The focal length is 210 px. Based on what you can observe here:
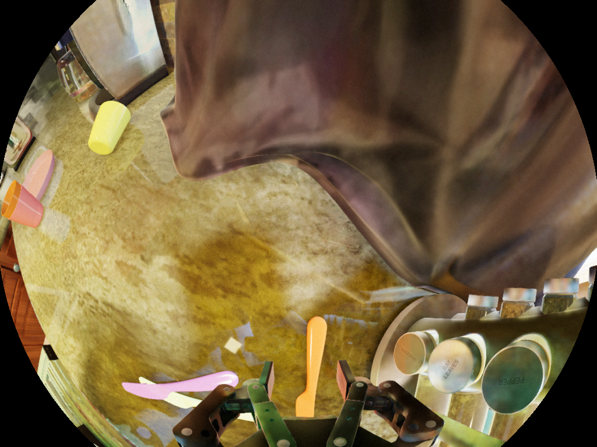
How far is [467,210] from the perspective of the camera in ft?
0.57

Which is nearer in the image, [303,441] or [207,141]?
[303,441]

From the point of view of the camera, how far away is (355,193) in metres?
0.26

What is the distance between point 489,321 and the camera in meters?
0.11

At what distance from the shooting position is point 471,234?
0.671 ft

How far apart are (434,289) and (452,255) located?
0.05 metres

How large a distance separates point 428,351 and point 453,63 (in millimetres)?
235

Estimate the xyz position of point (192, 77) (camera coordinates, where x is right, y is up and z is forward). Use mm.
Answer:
(-138, 191, 199)

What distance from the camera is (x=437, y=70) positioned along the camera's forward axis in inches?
4.23

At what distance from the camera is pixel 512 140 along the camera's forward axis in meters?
0.10

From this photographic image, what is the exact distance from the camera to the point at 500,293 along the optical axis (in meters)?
0.23

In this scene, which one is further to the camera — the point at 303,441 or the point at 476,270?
the point at 476,270

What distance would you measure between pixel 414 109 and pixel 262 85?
15.1cm

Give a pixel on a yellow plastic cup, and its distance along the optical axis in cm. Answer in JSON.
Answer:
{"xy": [106, 127], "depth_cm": 22.2}

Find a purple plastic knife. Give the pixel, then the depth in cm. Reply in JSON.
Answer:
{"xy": [206, 385], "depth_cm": 16.8}

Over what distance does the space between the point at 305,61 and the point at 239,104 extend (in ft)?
0.27

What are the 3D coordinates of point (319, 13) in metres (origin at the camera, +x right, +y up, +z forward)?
(0.020, 0.195, 0.121)

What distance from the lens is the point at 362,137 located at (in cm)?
23.8
